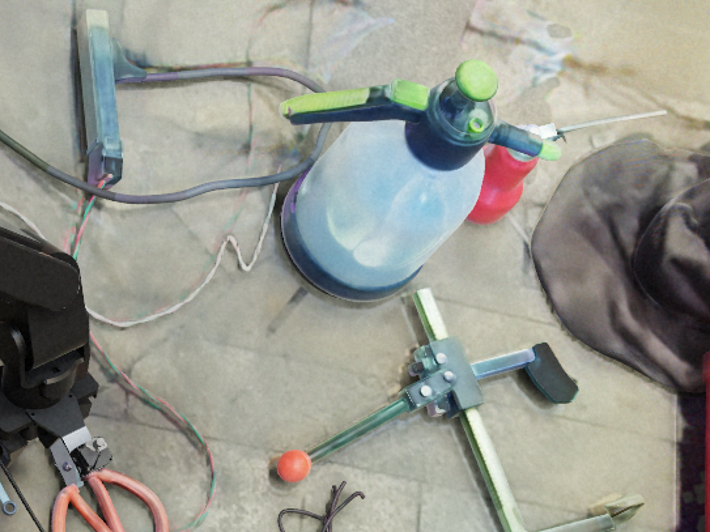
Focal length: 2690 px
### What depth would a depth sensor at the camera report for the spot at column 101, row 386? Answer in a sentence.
The spot at column 101, row 386 sits about 2.58 m away.

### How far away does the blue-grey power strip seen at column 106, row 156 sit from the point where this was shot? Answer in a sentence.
I'd estimate 2.63 m.

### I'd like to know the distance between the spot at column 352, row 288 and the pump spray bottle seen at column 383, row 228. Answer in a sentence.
They're about 0.12 m apart.

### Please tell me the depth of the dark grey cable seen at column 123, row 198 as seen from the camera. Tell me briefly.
Close to 2.61 m.

